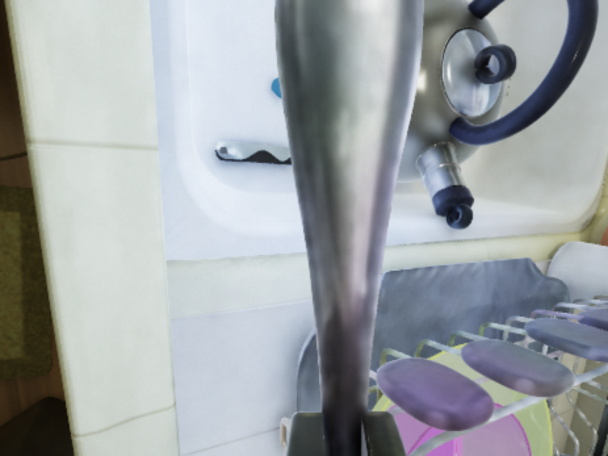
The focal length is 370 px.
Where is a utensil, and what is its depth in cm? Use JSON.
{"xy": [254, 157], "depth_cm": 39.1}
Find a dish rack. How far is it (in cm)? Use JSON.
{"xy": [434, 309], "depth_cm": 30.6}
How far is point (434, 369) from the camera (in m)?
0.192
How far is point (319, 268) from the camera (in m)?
0.071
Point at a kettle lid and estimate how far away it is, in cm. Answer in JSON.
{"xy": [474, 71], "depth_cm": 33.0}
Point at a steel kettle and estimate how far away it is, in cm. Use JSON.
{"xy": [439, 142], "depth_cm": 35.3}
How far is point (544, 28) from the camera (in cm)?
45.7
